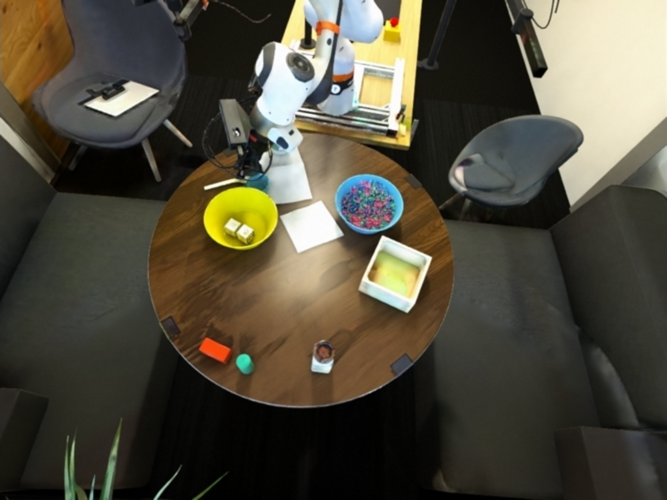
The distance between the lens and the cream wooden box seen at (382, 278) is 1.0 m.
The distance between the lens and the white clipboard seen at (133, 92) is 2.0 m.
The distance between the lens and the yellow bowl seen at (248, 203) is 1.0 m.
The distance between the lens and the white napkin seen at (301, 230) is 1.0 m.
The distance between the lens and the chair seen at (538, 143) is 1.7 m.
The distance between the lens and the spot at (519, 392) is 1.5 m.
